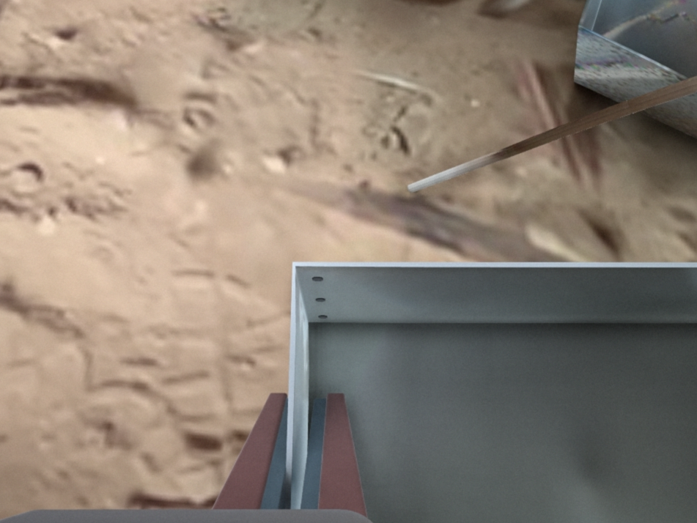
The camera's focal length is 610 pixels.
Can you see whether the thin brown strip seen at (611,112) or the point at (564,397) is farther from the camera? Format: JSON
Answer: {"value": "thin brown strip seen at (611,112)"}
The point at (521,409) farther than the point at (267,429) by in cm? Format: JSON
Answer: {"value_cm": 3.9}
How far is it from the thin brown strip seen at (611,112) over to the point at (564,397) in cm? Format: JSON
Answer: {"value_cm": 9.7}
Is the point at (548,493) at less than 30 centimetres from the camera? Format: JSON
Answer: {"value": true}
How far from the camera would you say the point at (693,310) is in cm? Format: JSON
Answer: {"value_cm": 16.4}
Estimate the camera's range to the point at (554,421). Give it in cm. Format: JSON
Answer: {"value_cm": 16.7}
